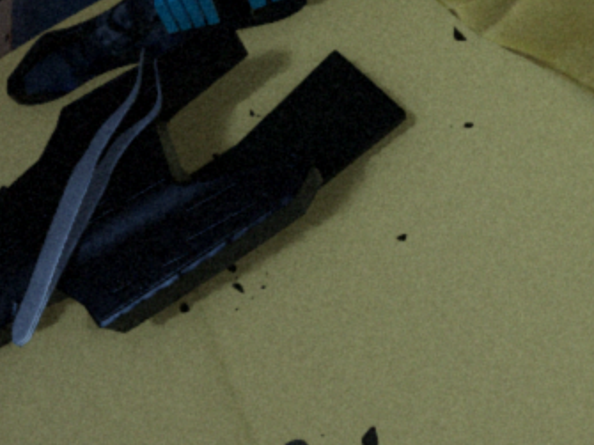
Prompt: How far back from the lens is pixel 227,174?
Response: 136 mm

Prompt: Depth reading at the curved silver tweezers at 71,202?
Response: 138 mm

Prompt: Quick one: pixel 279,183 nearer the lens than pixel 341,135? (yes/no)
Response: Yes

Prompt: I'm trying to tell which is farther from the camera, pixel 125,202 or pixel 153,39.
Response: Pixel 153,39

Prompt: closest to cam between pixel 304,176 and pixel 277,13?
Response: Pixel 304,176

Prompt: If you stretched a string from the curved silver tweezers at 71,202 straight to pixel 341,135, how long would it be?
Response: 100 mm

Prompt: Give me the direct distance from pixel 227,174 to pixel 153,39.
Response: 108 mm

